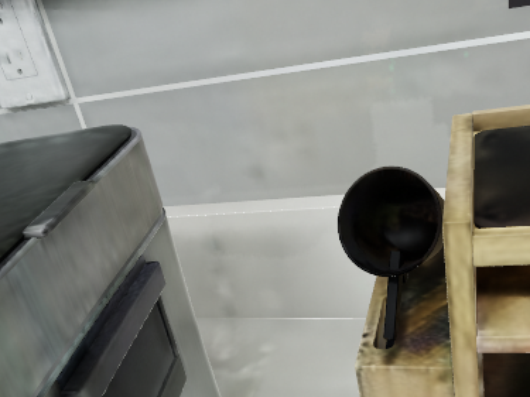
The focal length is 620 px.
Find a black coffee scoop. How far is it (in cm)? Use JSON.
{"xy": [400, 221], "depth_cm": 28.1}
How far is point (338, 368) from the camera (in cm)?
47.0
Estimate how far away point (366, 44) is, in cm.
42.3
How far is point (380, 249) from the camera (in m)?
0.279
